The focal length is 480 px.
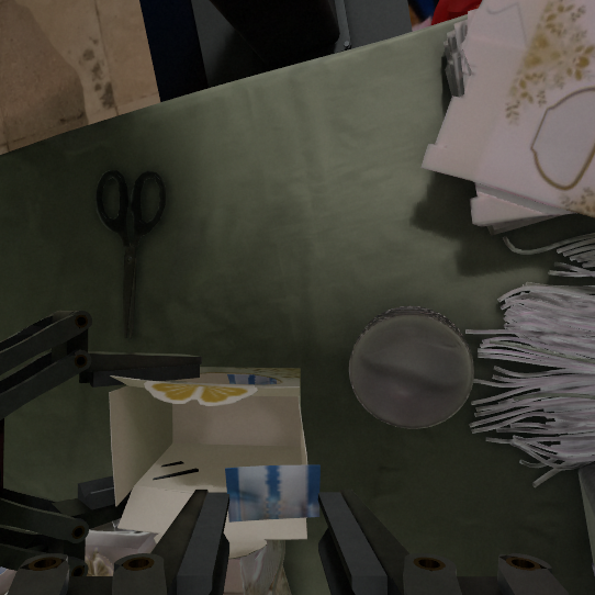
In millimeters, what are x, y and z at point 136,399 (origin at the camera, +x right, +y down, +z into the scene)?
(-85, 54, 247)

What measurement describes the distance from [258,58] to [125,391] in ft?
3.059

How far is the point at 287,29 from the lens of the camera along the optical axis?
2.792 feet

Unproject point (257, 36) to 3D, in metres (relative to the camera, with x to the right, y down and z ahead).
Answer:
(-0.072, -0.455, 0.854)

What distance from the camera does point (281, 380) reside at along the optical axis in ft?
0.914

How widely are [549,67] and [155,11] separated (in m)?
1.035

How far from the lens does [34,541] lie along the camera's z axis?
0.225 metres

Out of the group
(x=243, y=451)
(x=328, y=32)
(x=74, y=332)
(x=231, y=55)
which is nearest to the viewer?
(x=74, y=332)

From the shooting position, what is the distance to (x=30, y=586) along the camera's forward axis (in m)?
0.082

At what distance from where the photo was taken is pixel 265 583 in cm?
39.8

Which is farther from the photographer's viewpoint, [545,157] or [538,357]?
[538,357]

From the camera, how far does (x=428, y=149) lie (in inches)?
13.63

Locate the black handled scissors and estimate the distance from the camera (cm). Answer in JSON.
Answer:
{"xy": [119, 228], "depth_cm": 43.9}

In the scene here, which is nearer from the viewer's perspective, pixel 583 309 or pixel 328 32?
pixel 583 309

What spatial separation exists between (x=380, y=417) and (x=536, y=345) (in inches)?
5.10

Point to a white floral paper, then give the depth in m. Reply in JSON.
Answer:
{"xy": [553, 99], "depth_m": 0.328}

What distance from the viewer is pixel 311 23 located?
85.2 cm

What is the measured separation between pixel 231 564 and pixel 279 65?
918mm

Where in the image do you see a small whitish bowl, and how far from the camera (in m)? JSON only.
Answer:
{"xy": [383, 365], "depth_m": 0.372}

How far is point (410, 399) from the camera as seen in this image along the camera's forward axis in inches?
14.43
